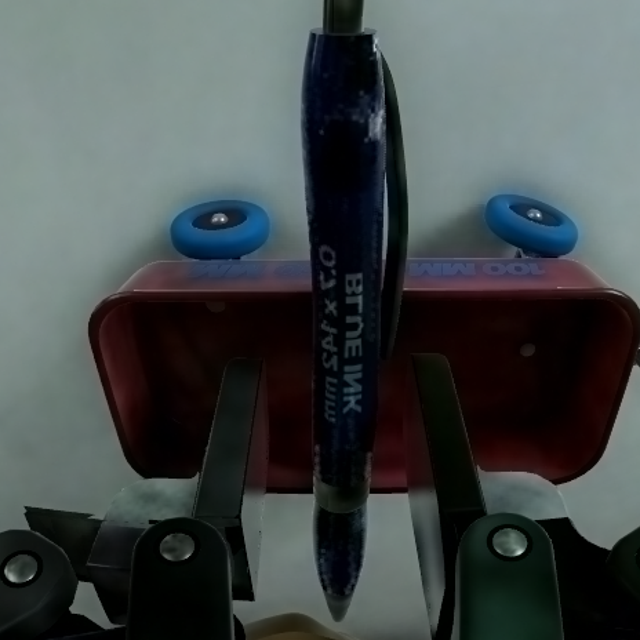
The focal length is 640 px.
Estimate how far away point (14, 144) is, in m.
0.13
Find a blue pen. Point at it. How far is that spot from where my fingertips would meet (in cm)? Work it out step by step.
Where the fingertips would meet: at (337, 397), depth: about 11.5 cm
Blue pen: at (353, 180), depth: about 8.0 cm
Forward = object depth - fingertip depth = 8.0 - 11.5 = -3.5 cm
Right of the fingertips: about 0.2 cm
Down from the fingertips: about -3.4 cm
Straight-line distance = sqrt(forward^2 + right^2 + down^2) = sqrt((-3.5)^2 + 0.2^2 + (-3.4)^2) = 4.9 cm
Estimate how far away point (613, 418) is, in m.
0.12
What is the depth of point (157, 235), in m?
0.14
